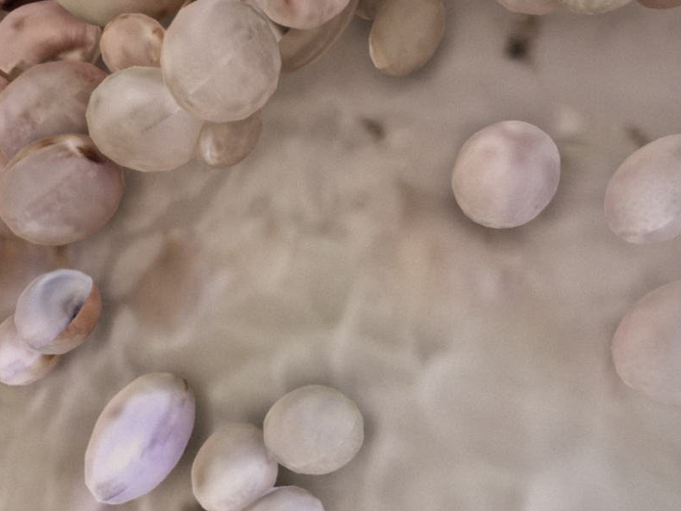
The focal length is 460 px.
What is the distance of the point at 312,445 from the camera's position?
0.157 m

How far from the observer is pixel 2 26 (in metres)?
0.224

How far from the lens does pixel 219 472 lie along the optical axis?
0.550ft

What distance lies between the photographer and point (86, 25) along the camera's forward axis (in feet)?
0.788

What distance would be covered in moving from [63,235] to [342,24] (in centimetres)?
15.6

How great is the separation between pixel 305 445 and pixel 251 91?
0.422 ft

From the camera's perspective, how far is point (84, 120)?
0.214 meters

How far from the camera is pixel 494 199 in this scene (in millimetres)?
157

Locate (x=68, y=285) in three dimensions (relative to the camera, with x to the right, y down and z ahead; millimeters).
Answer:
(-119, 13, 199)

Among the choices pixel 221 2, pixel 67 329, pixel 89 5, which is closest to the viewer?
pixel 221 2

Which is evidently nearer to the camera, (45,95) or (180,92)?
(180,92)

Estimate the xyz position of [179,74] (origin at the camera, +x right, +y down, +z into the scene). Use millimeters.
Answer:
(-57, -64, 162)

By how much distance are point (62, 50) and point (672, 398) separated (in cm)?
29.7

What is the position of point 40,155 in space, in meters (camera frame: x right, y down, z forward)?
(-0.129, -0.043, 0.198)

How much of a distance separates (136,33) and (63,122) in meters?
0.054

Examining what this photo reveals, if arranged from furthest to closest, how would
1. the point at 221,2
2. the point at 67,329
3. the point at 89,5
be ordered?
1. the point at 89,5
2. the point at 67,329
3. the point at 221,2

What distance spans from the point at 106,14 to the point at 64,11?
2.7 centimetres

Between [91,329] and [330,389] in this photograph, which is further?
[91,329]

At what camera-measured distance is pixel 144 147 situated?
19.3cm

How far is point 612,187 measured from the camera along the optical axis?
0.161 metres

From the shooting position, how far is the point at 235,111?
0.573ft

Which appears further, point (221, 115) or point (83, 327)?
point (83, 327)

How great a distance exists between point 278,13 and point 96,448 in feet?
0.573
